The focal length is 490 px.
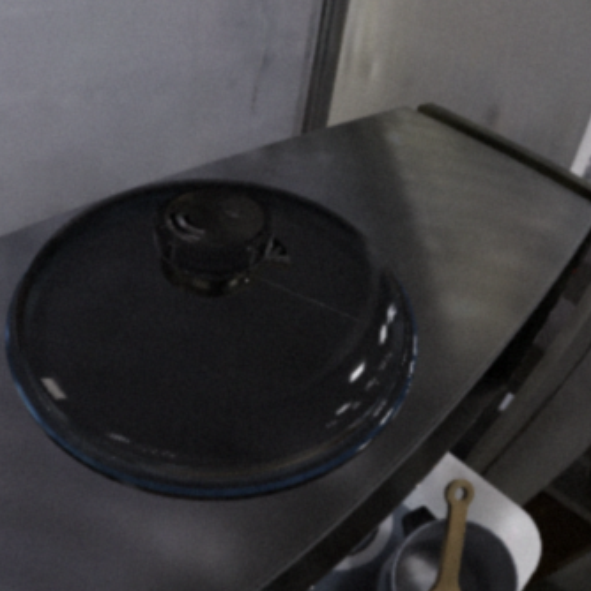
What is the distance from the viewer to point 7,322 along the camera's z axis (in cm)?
12.1

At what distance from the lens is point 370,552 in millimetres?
436

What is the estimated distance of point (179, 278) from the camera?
4.90 inches

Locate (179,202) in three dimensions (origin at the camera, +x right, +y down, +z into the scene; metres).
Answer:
(-0.031, -0.024, 0.124)

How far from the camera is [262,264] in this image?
0.134 meters

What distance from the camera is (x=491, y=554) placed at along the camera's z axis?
40.7 centimetres

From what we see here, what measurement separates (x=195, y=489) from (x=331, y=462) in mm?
31

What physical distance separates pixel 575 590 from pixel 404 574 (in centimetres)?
81.1

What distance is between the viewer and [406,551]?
43.5cm

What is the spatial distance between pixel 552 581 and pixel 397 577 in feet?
2.641

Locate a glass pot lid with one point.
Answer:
(275, 360)

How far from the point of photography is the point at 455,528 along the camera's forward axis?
39.8 cm

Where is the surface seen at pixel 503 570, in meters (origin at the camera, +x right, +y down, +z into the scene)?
(0.197, 0.268, 0.387)

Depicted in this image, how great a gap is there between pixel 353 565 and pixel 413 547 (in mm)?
63

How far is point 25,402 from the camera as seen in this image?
10.5cm
